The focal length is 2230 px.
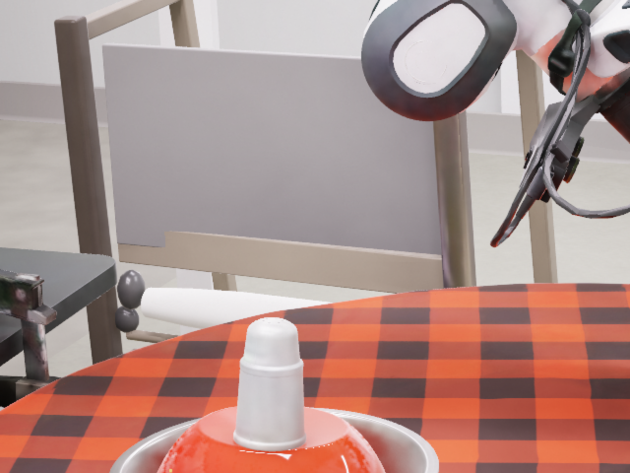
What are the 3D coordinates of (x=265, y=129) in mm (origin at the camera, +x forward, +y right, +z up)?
(2661, -59, 127)

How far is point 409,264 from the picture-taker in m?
2.618

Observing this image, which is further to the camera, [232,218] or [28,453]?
[232,218]

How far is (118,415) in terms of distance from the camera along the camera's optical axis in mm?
1634

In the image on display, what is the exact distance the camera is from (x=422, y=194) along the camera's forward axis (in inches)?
102.26

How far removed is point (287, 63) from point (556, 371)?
3.325ft

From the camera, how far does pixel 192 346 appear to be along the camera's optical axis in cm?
176.8

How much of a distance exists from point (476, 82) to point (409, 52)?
5.0 cm

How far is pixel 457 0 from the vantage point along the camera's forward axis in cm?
149.5

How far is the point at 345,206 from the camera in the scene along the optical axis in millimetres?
2645

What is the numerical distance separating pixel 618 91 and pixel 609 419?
238mm

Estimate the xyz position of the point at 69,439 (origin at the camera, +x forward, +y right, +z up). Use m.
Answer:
(1.592, -0.175, -0.145)

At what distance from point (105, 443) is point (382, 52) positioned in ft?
1.116

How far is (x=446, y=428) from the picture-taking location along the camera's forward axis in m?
1.581

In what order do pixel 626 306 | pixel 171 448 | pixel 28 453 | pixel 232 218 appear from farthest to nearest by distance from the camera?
pixel 232 218 > pixel 626 306 > pixel 28 453 > pixel 171 448

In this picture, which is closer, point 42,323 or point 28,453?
point 28,453

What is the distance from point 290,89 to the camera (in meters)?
2.630

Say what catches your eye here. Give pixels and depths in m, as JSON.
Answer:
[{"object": "light grey shaker", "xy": [273, 354], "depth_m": 1.279}]
